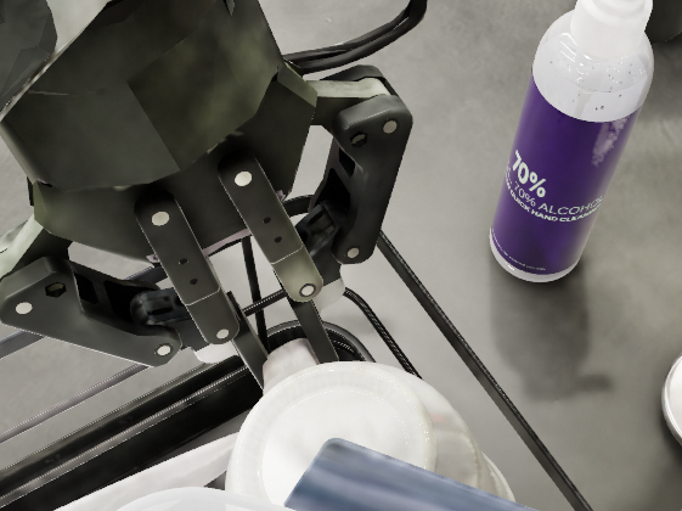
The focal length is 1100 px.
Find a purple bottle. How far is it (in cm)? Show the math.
Location: (557, 177)
Opposite edges: (532, 64), (639, 112)
Span in pixels = sqrt((639 - 532)^2 + (112 - 64)^2) = 117 px
Real span ≈ 4.6 cm
Distance from the camera = focal length * real span / span in pixels = 1100 * 4.6 / 117 = 43.2 cm
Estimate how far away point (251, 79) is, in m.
0.279
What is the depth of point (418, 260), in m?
0.542
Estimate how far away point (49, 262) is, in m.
0.308
